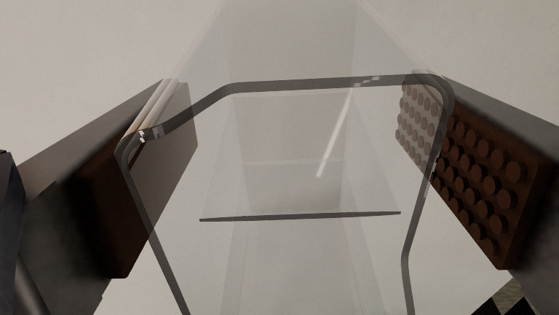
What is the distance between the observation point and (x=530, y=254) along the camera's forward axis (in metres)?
0.05

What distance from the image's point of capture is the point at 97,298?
0.168 feet

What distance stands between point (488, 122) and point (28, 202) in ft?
0.23

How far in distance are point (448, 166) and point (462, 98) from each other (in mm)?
14

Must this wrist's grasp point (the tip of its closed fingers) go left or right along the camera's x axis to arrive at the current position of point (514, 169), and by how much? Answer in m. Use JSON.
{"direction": "right", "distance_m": 0.029}

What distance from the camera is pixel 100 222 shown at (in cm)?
4.9

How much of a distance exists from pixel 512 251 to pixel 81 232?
65 millimetres

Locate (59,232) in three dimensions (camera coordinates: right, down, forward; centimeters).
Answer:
(-2.9, 1.0, 4.3)

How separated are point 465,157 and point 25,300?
0.229ft

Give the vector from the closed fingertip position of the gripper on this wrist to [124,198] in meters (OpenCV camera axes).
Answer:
(-0.030, 0.023, -0.047)

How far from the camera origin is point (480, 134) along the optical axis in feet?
0.19

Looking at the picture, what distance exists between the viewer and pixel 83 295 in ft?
0.16

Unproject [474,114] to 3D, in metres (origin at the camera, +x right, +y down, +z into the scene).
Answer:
(0.036, -0.008, 0.061)

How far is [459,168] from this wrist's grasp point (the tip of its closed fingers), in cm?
5.2

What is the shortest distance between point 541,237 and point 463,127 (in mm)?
22

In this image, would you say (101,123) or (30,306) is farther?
(101,123)

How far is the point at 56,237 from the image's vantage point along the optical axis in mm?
43

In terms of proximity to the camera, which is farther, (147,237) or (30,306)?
(147,237)

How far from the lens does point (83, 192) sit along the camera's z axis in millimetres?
46

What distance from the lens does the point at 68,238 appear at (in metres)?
0.04

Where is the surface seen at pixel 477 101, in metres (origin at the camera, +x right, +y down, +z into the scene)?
(0.039, -0.011, 0.064)

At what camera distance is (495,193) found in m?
0.05
